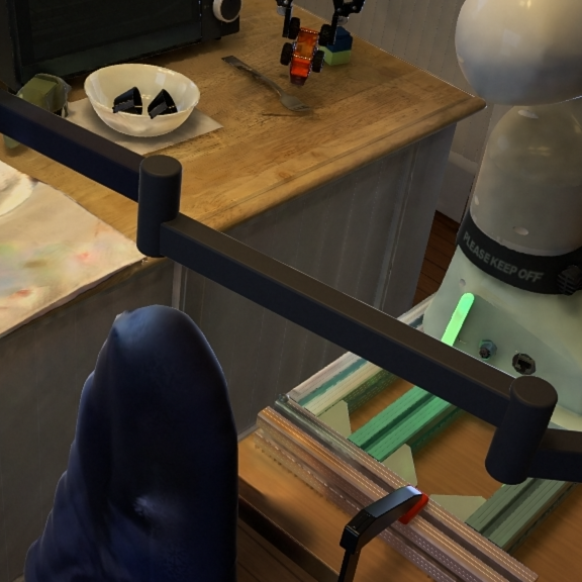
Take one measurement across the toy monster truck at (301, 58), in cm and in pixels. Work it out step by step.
True size ~ 7.1 cm
Edges: (296, 84), (308, 29)
Size in pixels = sqrt((308 - 296)**2 + (84 - 29)**2) = 56 px
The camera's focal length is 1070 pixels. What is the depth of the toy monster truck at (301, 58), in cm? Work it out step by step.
Distance = focal length * true size / size in pixels = 1070 * 7.1 / 56 = 135.7 cm
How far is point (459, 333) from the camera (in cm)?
100.7
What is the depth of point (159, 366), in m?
0.66
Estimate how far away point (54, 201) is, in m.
1.15
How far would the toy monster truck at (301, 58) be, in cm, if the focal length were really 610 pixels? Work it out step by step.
Distance = focal length * true size / size in pixels = 610 * 7.1 / 56 = 77.3 cm
